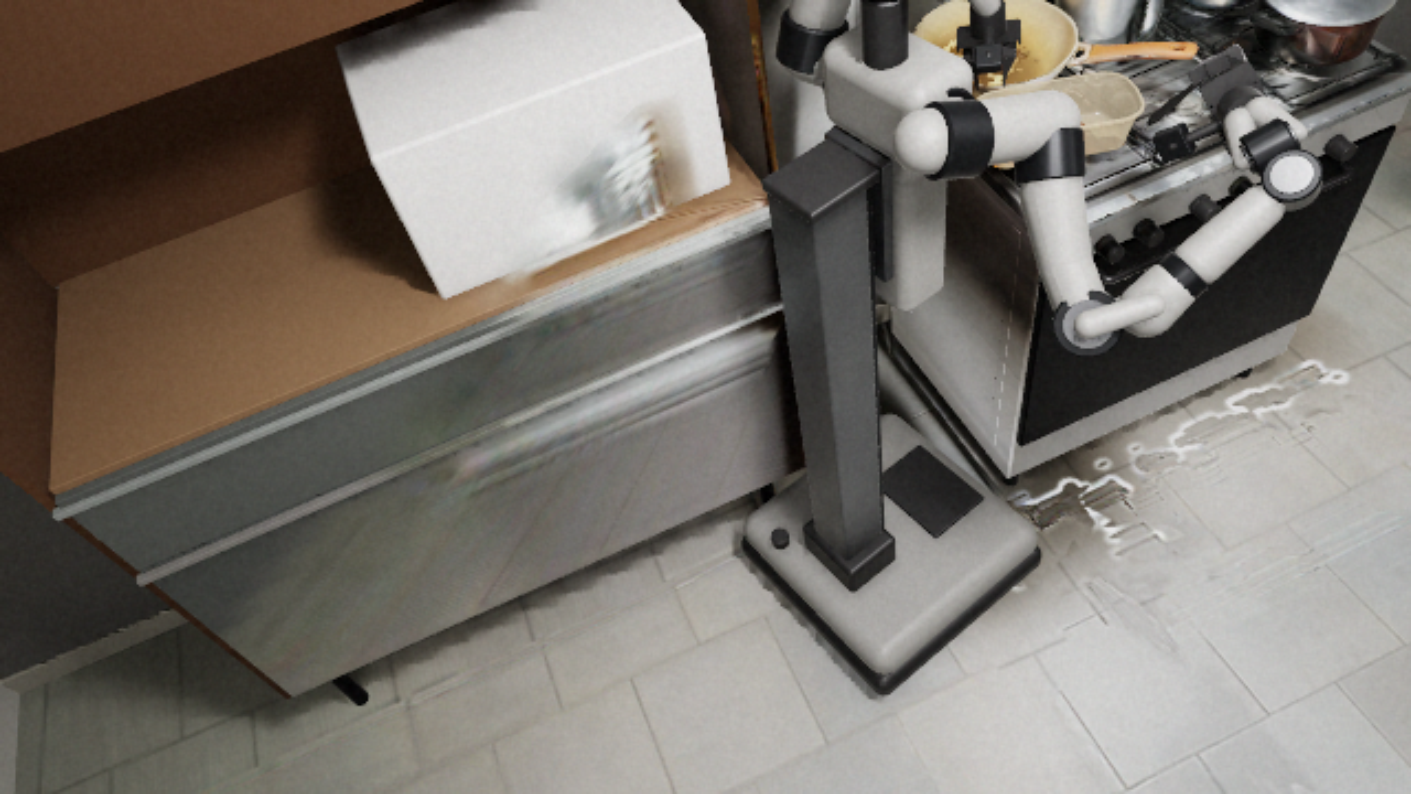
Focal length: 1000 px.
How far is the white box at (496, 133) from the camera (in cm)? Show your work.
Physical span: about 50.4 cm
Endpoints: (379, 176), (707, 56)
Apparent span = sqrt((707 - 379)^2 + (176 - 56)^2) = 349 px
Depth = focal length * physical span / apparent span = 1000 * 50.4 / 349 = 144.4 cm
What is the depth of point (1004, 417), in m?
2.180
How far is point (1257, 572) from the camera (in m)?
2.186
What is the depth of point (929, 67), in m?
1.275
